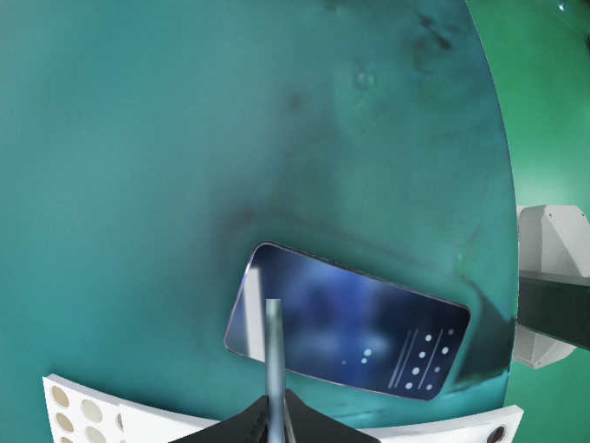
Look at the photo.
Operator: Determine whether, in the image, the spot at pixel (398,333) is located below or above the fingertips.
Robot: Above.
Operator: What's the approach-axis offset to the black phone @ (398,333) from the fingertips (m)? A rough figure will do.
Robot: 0.06 metres.
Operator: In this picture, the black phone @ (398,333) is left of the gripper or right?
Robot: Right.
